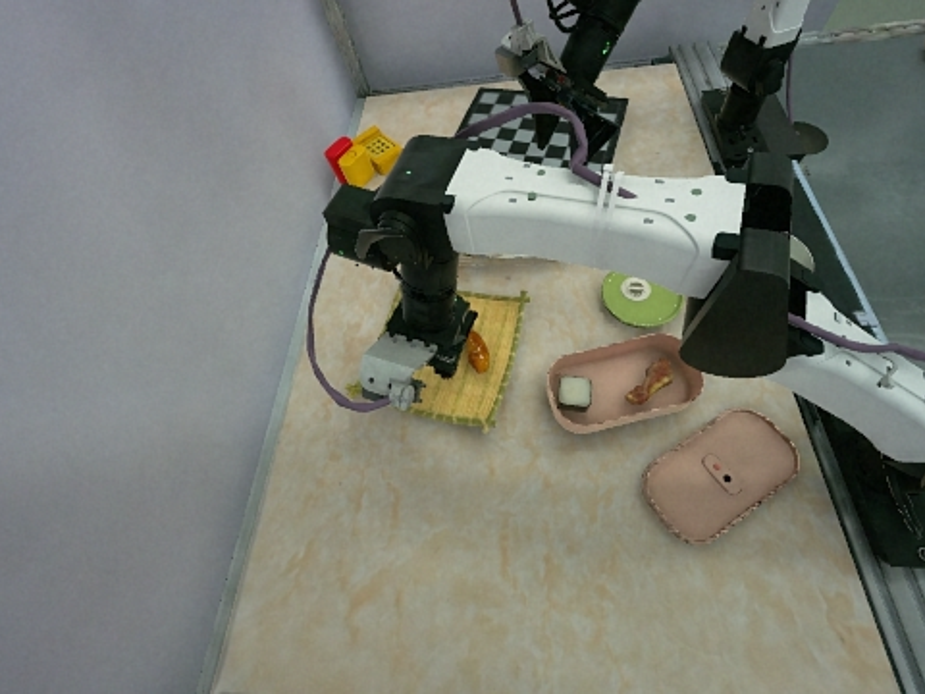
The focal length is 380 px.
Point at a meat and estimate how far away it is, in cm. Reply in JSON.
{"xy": [644, 392], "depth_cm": 49.9}
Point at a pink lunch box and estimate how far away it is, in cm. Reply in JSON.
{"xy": [621, 363], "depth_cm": 54.1}
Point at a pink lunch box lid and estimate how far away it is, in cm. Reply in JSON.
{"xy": [740, 465], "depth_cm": 46.2}
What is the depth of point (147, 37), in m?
0.419
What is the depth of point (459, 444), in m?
0.521
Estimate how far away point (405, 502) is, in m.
0.496
